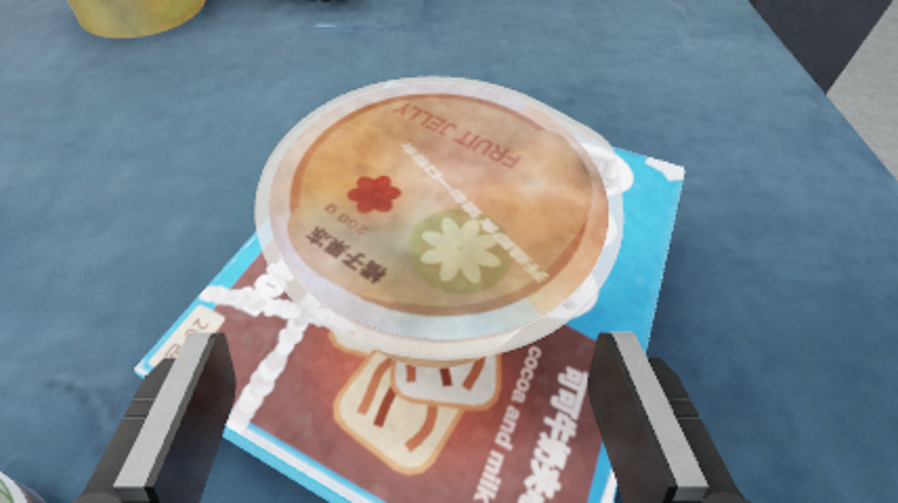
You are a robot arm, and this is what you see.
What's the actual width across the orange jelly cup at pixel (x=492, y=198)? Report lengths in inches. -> About 3.5 inches
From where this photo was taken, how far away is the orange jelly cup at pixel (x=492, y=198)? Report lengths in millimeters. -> About 134 millimeters
